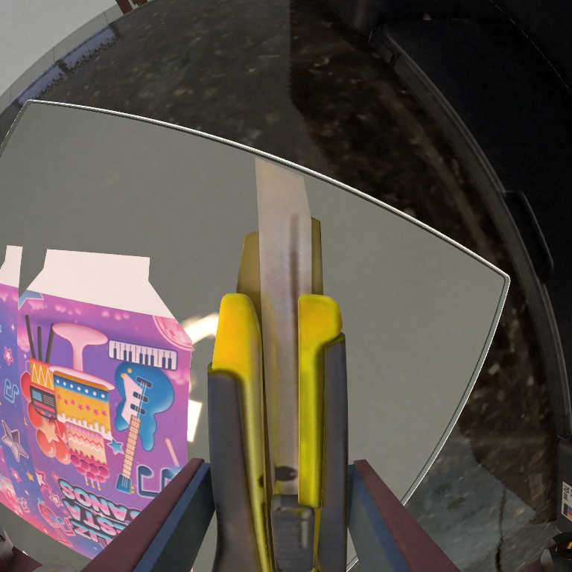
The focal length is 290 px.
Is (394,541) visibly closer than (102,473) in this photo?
Yes

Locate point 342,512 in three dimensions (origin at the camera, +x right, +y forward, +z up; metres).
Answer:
(0.017, 0.065, -0.066)

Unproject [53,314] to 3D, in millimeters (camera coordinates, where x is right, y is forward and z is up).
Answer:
(-106, 102, -13)

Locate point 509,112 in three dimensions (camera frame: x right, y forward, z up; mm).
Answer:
(106, 91, 83)

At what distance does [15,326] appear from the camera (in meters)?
0.102

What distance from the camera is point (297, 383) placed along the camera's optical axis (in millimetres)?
71

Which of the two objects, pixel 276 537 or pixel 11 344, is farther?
pixel 11 344

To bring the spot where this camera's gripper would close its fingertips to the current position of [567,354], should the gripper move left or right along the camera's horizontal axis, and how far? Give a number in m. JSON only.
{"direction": "right", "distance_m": 0.133}

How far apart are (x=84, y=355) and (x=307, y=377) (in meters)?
0.098

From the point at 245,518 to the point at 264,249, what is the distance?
0.251ft

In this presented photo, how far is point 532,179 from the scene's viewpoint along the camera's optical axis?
89 millimetres

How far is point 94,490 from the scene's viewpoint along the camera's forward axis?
0.098 meters

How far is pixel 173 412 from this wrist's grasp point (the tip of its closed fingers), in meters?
0.049

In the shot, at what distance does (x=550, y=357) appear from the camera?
0.305 ft

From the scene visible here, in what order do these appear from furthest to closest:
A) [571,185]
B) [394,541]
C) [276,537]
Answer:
[571,185], [276,537], [394,541]

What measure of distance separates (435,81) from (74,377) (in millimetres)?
205

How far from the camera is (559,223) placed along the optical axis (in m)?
0.089

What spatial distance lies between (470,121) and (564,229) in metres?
0.068

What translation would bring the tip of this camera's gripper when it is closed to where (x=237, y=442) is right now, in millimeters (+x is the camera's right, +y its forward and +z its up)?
(-10, -16, 29)

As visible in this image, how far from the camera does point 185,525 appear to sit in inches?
1.97

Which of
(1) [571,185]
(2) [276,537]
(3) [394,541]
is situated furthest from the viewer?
(1) [571,185]

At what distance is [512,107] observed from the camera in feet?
0.298

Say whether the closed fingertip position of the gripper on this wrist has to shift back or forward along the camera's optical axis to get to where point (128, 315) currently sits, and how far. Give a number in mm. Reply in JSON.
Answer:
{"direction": "forward", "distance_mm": 21}

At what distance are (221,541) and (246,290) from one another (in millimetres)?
79

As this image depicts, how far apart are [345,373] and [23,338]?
0.494ft

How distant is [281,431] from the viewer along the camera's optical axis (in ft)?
0.231

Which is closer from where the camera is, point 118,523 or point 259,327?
point 259,327
